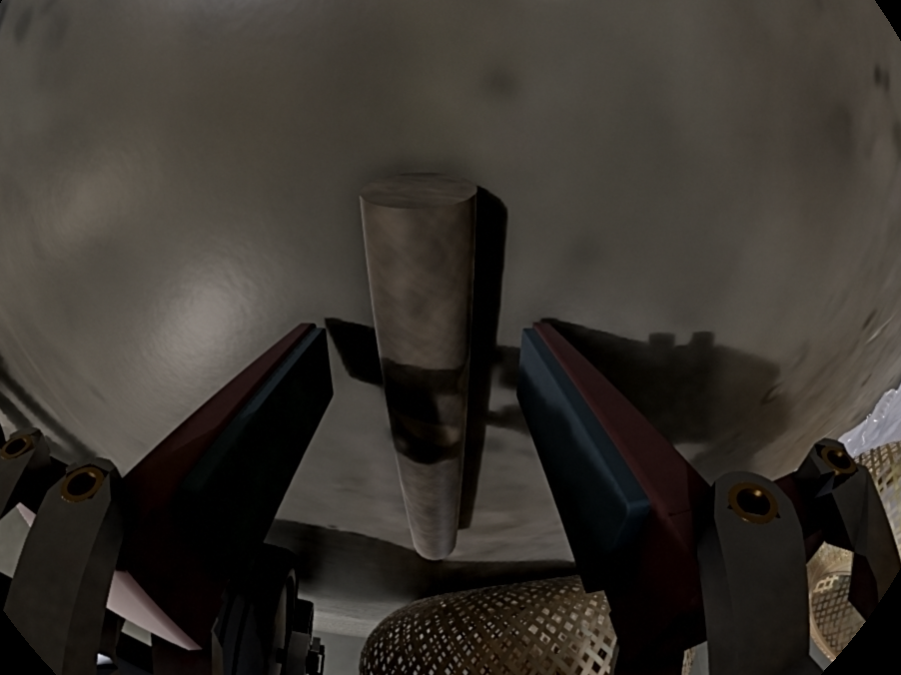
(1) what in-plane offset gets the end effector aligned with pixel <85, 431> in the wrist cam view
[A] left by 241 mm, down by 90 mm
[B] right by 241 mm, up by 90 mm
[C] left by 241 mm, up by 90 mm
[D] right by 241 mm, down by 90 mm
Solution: [A]
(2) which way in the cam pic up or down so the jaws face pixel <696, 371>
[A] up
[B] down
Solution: [B]
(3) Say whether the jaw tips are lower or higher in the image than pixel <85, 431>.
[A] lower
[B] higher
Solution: [B]
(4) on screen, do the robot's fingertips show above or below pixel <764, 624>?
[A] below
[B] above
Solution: [B]
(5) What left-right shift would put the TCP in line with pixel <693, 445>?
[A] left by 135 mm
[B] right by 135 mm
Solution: [B]
